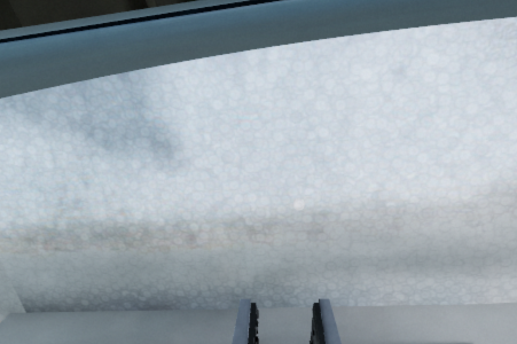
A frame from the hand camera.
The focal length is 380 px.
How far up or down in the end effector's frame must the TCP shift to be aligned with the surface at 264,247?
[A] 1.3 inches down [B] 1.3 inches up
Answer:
A
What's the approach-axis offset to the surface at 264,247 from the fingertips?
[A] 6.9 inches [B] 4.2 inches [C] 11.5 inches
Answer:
B
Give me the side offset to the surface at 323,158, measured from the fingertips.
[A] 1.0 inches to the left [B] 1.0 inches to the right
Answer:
B
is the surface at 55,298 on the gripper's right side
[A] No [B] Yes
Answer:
A
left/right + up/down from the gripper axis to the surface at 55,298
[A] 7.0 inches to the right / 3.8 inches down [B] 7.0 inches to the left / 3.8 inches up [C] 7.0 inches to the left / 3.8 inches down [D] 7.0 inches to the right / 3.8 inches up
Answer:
C
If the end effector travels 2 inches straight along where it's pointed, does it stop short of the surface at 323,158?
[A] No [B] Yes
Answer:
B
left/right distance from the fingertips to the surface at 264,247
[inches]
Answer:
0.4 inches to the left
